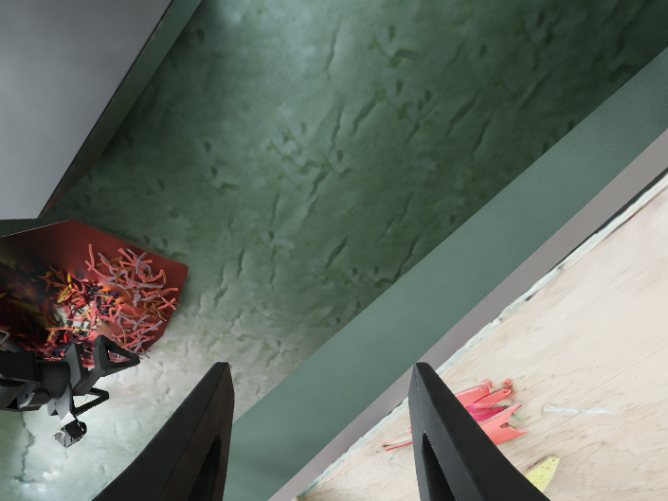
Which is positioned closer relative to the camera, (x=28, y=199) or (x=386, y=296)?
(x=28, y=199)

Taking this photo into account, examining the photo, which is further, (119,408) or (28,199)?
(119,408)

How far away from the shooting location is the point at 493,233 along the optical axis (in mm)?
1090

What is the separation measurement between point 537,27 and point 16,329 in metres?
1.50

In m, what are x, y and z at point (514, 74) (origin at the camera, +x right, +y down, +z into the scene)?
(0.367, -0.358, 0.865)

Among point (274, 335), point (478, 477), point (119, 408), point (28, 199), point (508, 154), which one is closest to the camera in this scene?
point (478, 477)

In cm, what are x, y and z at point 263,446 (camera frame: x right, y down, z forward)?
(-27.6, 77.1, 165.7)

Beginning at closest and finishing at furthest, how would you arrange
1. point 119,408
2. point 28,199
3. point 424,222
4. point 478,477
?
point 478,477 → point 28,199 → point 424,222 → point 119,408

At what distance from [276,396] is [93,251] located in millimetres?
769

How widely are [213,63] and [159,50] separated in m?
0.14

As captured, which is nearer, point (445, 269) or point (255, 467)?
point (445, 269)

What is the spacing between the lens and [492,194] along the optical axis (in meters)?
1.02

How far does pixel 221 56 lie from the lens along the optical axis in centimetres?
83.3

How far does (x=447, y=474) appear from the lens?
75 mm

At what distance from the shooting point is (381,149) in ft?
3.12

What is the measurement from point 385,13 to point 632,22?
1.542ft

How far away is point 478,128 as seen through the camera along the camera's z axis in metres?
0.93

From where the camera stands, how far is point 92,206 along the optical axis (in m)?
1.03

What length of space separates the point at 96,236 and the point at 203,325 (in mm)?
395

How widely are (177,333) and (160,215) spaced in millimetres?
424

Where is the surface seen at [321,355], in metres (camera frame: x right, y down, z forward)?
(-0.040, 0.337, 1.353)

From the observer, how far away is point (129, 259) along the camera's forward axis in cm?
107.4

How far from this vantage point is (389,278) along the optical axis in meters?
1.17
